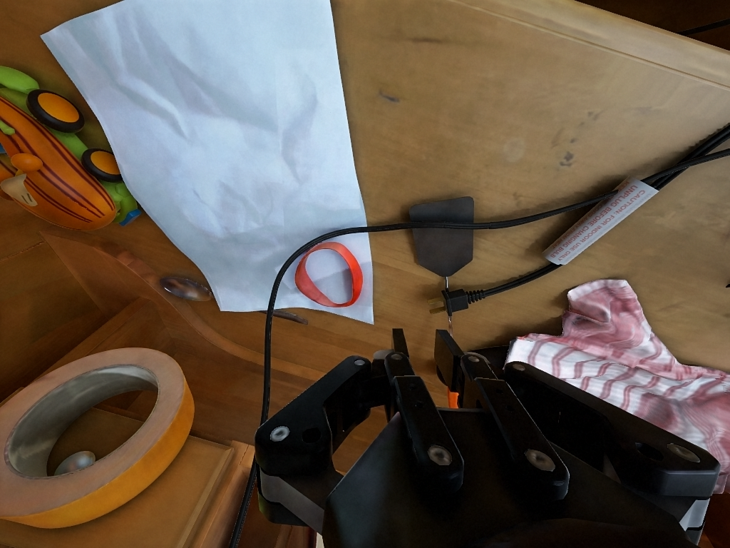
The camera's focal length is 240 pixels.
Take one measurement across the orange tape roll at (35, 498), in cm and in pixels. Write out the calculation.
Actual size ~ 12.3 cm
Opposite edges: (60, 367), (116, 508)
Size in pixels = sqrt((116 - 60)**2 + (508 - 367)**2) = 152 px
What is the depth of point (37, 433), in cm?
19.0
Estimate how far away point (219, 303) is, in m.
0.320
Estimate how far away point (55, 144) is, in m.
0.194
